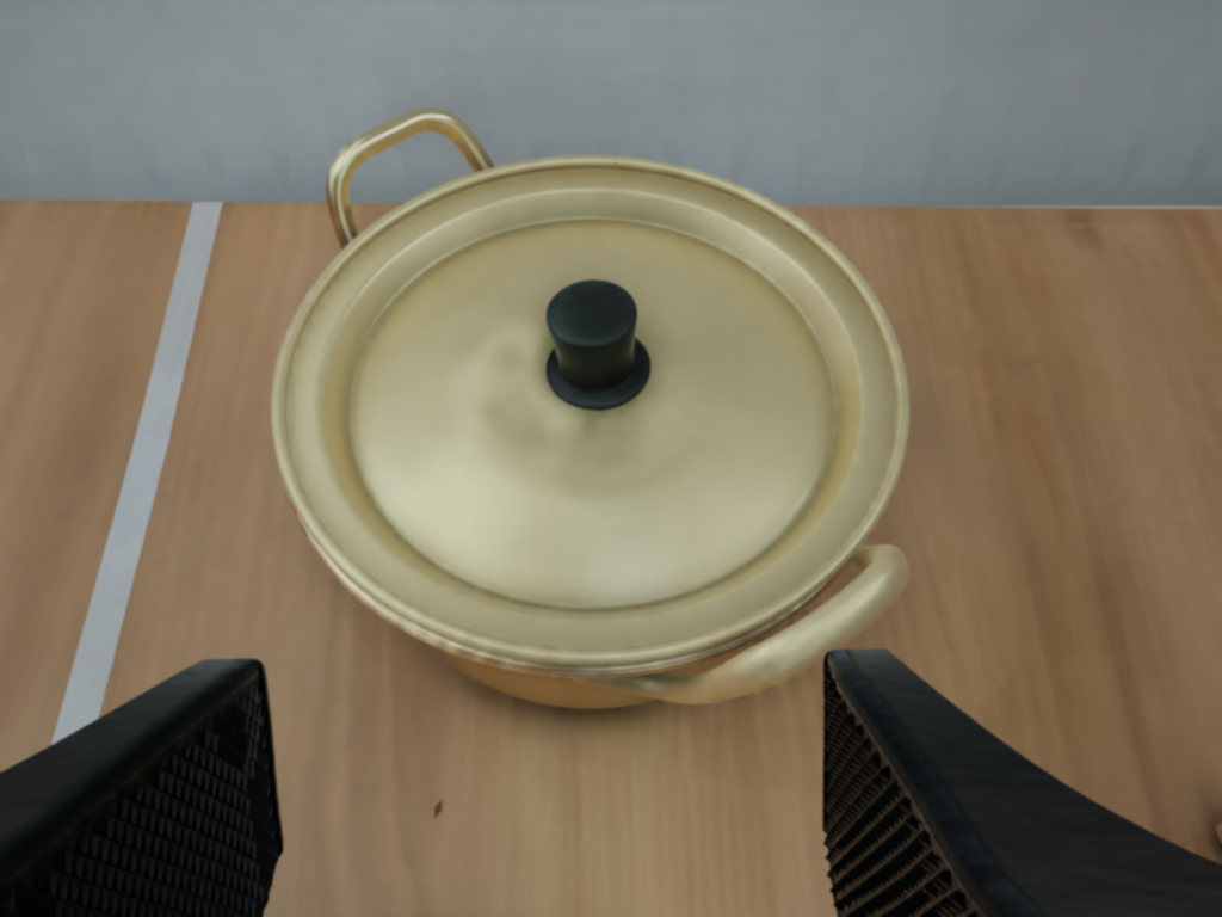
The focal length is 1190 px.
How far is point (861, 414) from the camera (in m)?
0.32
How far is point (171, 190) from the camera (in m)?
0.46
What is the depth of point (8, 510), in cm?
38.4
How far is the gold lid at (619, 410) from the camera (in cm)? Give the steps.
Real size ≈ 16.8 cm
Edges: (271, 410), (909, 410)
Size in pixels = 909 − 271 = 638 px
Distance from the camera = focal length × real size ÷ size in pixels = 1190 × 16.8 ÷ 638 = 31.3 cm
